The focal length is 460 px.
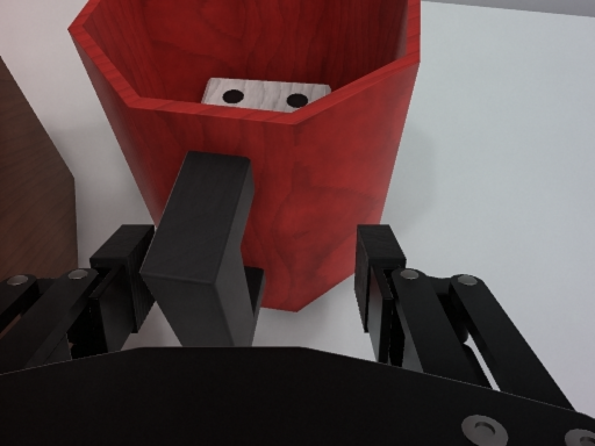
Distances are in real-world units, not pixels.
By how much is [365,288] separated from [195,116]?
0.174 ft

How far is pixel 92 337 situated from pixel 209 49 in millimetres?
126

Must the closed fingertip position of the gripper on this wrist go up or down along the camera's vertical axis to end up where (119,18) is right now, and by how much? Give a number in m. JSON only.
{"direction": "up", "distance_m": 0.071}

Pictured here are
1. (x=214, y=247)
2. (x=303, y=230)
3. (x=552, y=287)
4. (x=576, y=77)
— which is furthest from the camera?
(x=576, y=77)

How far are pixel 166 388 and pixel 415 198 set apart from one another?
0.576ft

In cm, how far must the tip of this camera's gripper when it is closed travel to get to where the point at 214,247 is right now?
2.1

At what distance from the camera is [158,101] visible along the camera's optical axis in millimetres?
104

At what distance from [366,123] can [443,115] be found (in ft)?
0.473

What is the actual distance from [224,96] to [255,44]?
0.030 m

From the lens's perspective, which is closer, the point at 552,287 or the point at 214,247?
the point at 214,247

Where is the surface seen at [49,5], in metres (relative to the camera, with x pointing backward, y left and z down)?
(-0.307, 0.164, -0.144)

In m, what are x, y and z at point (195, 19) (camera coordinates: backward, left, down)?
(-0.168, 0.037, -0.074)

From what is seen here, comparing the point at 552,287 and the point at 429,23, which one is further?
the point at 429,23

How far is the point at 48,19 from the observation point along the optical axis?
0.976 feet

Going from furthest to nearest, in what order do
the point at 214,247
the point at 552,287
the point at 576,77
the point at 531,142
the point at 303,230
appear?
the point at 576,77 → the point at 531,142 → the point at 552,287 → the point at 303,230 → the point at 214,247

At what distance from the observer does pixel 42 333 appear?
7.1 cm

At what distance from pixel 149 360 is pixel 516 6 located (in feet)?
1.096

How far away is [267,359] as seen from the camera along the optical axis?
0.061 metres

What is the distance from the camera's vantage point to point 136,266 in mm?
101

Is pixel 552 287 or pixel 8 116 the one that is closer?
pixel 8 116

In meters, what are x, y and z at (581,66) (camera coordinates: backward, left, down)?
(-0.268, -0.164, -0.090)

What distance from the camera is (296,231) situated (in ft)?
0.441

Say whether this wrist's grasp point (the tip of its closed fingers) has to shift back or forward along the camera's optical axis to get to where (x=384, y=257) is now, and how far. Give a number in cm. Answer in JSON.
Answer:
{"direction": "back", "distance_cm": 1.9}

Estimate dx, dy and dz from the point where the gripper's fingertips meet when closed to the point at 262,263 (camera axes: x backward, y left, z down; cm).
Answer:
(-3.7, 0.2, 0.4)

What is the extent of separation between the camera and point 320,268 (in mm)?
164

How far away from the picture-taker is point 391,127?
126mm

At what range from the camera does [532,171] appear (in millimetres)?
223
